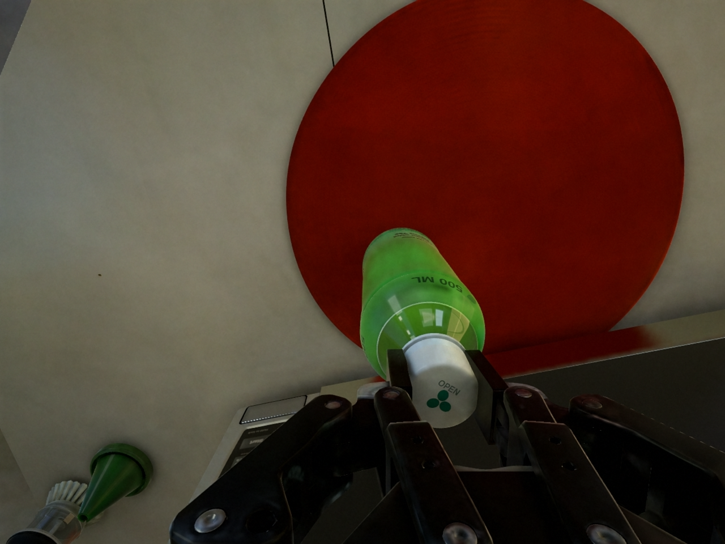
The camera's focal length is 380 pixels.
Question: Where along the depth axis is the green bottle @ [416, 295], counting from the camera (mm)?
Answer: 181 mm

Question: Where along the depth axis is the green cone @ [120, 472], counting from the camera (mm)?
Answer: 425 mm

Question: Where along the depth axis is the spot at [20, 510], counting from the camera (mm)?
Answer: 571 mm

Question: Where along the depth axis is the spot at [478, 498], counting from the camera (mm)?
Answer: 82 mm

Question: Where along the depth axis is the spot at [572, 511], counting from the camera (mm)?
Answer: 71 mm

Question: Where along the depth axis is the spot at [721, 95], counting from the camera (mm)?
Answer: 335 mm

